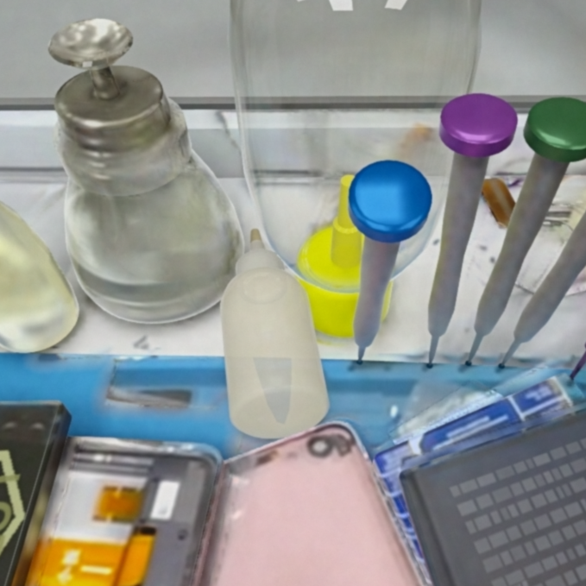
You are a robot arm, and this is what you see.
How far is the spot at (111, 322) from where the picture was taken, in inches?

10.2 inches

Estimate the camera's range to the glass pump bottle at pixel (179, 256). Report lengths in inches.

9.2 inches

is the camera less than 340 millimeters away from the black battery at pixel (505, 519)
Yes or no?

yes

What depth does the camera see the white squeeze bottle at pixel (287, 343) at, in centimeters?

20.4 centimeters

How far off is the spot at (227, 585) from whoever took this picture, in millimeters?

180 millimeters

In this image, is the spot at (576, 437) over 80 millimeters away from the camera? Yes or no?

yes

